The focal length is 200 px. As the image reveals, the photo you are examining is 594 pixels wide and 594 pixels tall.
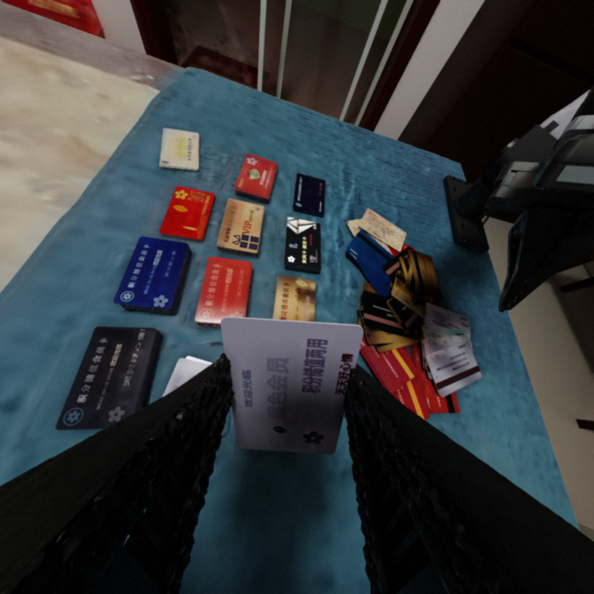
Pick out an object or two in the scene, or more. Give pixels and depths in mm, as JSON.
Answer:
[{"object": "heaped card", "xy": [442, 406], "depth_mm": 267}, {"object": "lilac card", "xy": [304, 416], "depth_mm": 99}]

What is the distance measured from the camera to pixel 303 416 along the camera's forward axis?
99 mm

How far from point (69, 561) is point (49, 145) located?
0.48 m

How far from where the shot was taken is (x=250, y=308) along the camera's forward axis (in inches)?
10.27

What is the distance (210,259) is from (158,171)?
181mm

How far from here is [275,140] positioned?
1.297ft

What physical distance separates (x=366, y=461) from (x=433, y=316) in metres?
0.30

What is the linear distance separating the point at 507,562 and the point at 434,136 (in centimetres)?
191.2

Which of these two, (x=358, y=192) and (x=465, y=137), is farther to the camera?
(x=465, y=137)

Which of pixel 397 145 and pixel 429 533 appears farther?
pixel 397 145

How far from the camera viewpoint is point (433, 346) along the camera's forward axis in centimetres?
28.6

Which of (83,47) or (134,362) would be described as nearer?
(134,362)

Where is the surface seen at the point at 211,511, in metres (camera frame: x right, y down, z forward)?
(-0.077, 0.193, 0.183)

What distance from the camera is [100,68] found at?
37.1 centimetres

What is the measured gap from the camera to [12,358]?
7.54 inches

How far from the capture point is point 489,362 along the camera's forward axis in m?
0.31

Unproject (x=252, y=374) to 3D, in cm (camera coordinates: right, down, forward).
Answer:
(-1.9, 3.3, 8.8)

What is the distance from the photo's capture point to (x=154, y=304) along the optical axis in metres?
0.22
